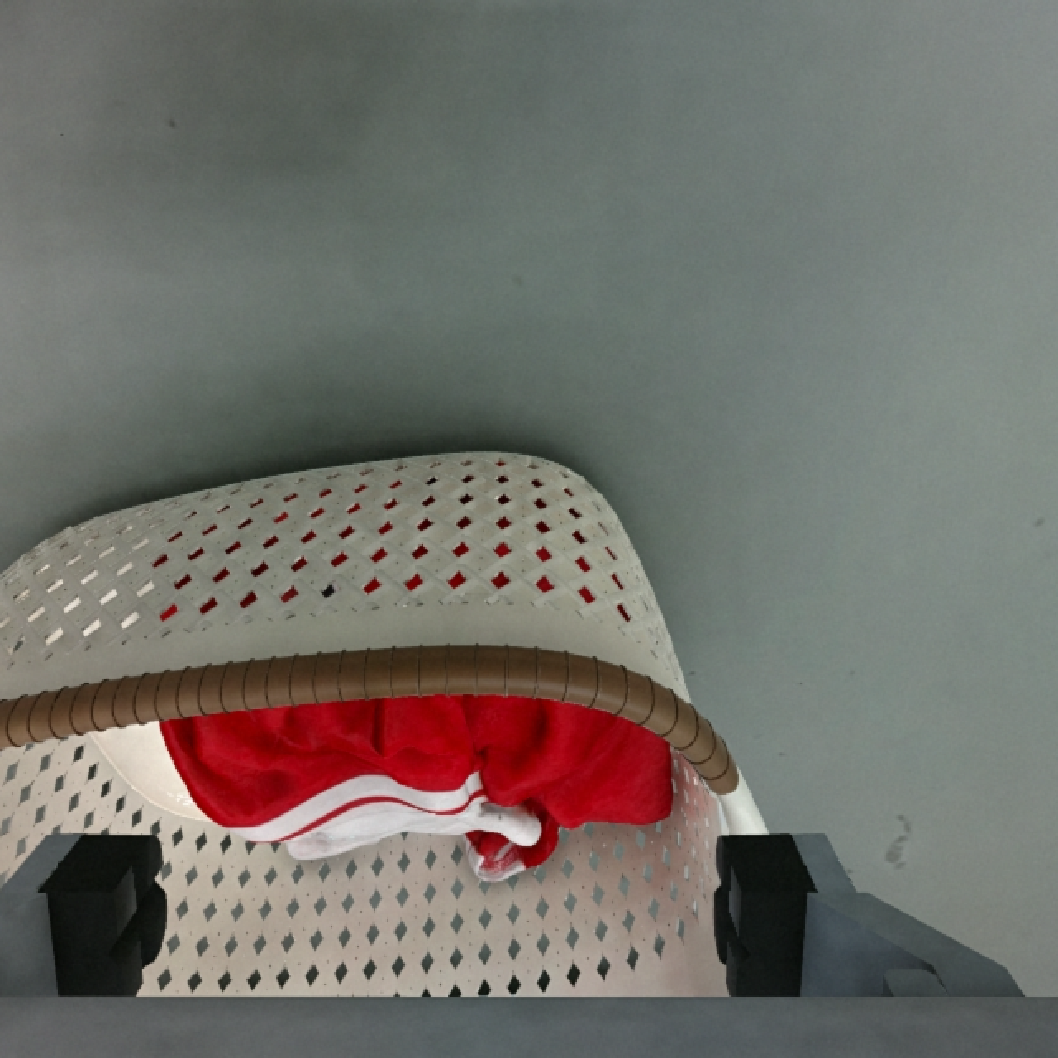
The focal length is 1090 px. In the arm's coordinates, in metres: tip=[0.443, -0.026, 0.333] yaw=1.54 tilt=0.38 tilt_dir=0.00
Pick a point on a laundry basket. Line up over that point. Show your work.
Laundry basket: pixel (81, 620)
Where the gripper would land: (480, 234)
Gap right in the picture ≈ -0.121 m
Gap up in the picture ≈ -0.083 m
Picture right, in the arm's axes = (cos(yaw), sin(yaw)) = (cos(1.54), sin(1.54)) = (0.031, 1.000)
Picture up, in the arm's axes = (-sin(yaw), cos(yaw)) = (-1.000, 0.031)
Move = gap right × picture right + gap up × picture up = -0.121 × (0.031, 1.000) + (-0.083) × (-1.000, 0.031) = (0.079, -0.124) m
Goal = tip + move = (0.443, -0.026) + (0.079, -0.124) = (0.522, -0.150) m
Distance to move = √(0.079² + (-0.124)²) = 0.147 m
Lined up to begin with (within 0.02 m)? 0.147 ≥ 0.02, so no
